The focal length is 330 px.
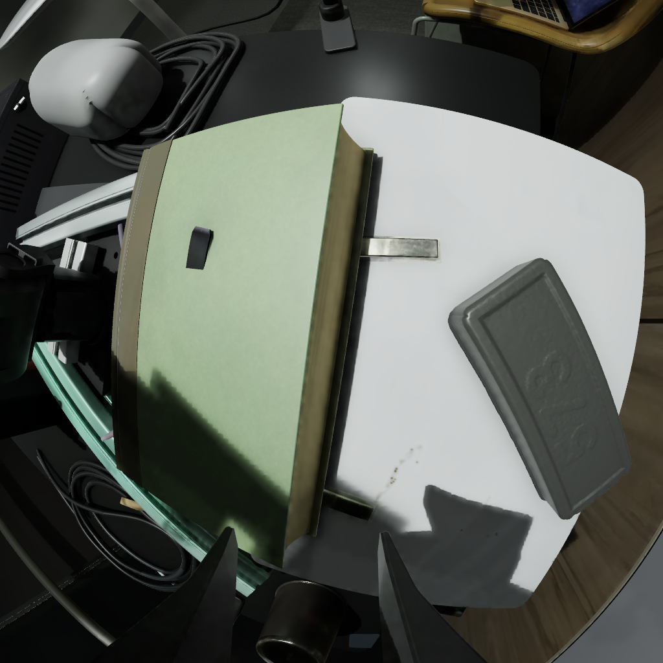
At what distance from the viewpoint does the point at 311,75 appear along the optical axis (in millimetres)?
221

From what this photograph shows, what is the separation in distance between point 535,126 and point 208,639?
0.342 meters

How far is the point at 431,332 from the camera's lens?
0.154 meters

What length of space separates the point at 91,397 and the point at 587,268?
36.9cm

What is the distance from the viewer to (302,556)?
0.560ft

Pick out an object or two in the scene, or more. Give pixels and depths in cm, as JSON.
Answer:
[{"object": "grey rectangular block", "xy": [537, 401], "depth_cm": 11.9}, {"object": "white case", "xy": [101, 92], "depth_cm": 18.0}, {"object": "light green hardcover book", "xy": [190, 358], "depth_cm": 14.5}, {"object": "dark cable coil", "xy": [201, 109], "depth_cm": 23.2}]

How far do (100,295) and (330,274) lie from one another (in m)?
0.205

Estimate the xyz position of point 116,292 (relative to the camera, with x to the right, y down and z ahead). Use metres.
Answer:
(-0.132, -0.024, 0.170)

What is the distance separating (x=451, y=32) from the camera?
0.754 m

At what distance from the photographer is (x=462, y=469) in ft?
0.500

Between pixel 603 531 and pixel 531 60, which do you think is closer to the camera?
pixel 603 531

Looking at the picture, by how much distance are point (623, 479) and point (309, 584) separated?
479 millimetres

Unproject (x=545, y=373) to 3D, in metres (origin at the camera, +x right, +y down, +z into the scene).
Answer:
(0.091, 0.018, 0.118)

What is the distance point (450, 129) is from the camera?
14.7 cm

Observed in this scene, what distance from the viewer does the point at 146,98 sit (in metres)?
0.221

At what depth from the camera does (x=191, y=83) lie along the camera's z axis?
0.231 meters

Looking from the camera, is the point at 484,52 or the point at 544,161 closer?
the point at 544,161

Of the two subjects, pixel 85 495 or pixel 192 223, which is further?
pixel 85 495
